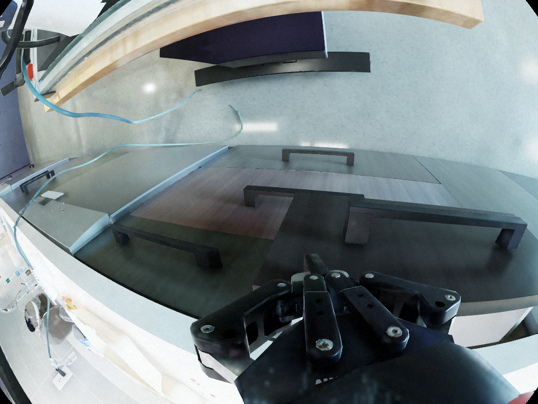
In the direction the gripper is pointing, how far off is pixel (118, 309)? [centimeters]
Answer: 2.6 cm
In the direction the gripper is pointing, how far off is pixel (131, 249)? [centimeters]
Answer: 15.4 cm
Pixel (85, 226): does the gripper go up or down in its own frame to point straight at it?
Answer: Down
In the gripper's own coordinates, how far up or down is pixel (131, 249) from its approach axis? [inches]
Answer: Down: 2.1 in
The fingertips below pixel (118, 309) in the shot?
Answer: No
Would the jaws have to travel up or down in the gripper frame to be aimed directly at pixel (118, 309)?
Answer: Down
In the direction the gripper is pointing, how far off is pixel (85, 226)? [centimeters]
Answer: 18.3 cm
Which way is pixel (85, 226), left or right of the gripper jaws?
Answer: Left
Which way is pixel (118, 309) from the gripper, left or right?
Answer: Left
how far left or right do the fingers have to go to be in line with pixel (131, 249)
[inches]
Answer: Left: 10.3 in
